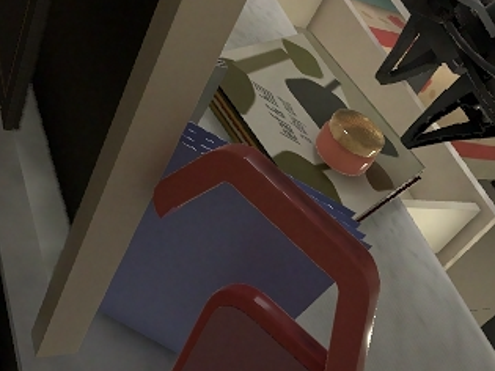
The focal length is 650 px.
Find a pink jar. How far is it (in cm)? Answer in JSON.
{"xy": [332, 157], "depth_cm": 59.1}
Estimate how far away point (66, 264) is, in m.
0.32
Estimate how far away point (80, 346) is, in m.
0.39
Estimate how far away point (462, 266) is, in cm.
201.7
